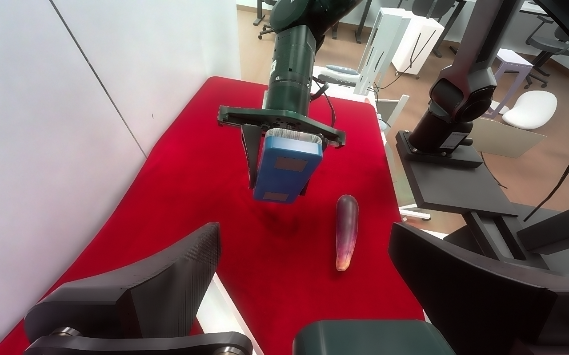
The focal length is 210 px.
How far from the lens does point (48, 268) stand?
33.0 centimetres

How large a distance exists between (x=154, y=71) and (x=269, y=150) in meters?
0.474

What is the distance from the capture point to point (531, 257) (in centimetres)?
37.8

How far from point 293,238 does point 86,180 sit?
1.263 ft

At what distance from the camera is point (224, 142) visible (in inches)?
21.55

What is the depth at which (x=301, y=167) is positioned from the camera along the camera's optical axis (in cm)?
20.3

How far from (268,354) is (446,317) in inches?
11.76

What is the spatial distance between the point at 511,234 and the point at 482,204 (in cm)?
6.8

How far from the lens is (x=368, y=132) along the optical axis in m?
0.641

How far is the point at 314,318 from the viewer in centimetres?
32.4

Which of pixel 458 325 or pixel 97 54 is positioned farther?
pixel 97 54

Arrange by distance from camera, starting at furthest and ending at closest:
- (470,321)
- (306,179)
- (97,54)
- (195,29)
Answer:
1. (195,29)
2. (97,54)
3. (306,179)
4. (470,321)

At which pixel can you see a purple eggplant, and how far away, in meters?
(350,204), 0.413 meters

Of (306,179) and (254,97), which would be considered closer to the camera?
(306,179)

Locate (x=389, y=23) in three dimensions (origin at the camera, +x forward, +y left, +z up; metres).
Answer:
(1.237, -0.624, 0.919)

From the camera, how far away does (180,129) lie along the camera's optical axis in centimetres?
56.2

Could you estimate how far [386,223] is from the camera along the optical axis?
0.443m

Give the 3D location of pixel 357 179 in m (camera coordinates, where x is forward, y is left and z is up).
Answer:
(0.514, -0.180, -0.005)
